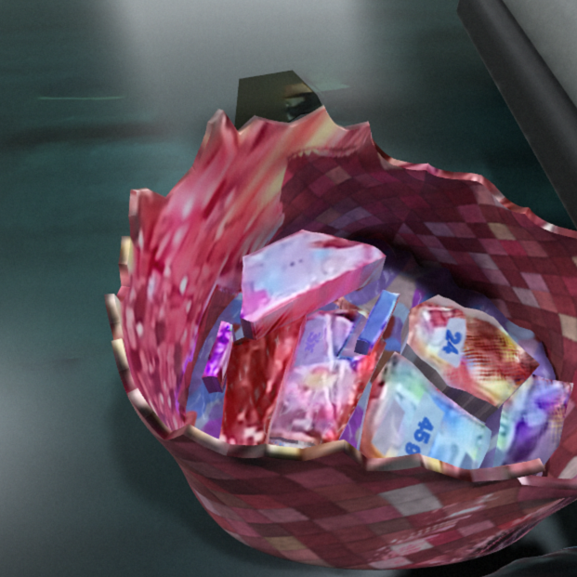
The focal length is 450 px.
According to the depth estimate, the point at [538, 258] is 0.318 metres from the camera.
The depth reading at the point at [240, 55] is 0.768 metres.
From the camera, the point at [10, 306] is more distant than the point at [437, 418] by 0.201 metres.
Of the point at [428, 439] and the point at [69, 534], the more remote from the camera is the point at [69, 534].
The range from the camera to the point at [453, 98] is 0.697 metres.
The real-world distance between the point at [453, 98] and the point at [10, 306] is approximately 0.672 metres.
